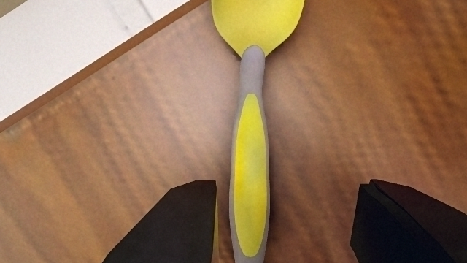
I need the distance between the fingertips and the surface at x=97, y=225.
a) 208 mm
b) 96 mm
b)

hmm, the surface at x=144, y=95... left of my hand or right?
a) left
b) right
a)

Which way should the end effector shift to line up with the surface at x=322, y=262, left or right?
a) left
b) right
b)

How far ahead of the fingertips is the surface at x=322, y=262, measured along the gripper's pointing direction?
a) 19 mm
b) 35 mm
b)

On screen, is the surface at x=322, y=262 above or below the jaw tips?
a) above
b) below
b)

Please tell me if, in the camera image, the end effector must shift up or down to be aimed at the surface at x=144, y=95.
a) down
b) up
b)

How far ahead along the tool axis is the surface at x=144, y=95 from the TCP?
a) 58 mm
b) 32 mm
a)

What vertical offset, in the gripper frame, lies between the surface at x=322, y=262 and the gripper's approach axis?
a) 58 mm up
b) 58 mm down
b)

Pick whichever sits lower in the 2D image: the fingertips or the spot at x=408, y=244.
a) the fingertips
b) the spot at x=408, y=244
b)

